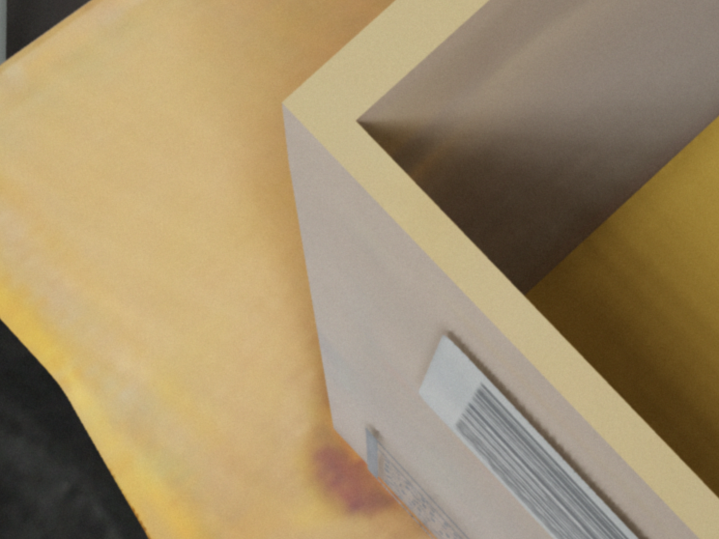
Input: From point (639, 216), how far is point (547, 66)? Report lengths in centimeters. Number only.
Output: 23.9
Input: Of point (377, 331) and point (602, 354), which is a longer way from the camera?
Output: point (602, 354)
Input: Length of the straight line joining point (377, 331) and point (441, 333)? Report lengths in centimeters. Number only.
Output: 5.7
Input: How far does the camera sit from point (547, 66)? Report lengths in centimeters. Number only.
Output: 39.8
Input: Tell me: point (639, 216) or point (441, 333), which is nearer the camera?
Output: point (441, 333)
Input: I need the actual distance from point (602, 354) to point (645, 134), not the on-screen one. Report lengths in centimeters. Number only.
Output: 8.6
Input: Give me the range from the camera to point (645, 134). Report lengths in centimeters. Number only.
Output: 55.5
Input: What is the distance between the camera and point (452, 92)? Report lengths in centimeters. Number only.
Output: 35.9
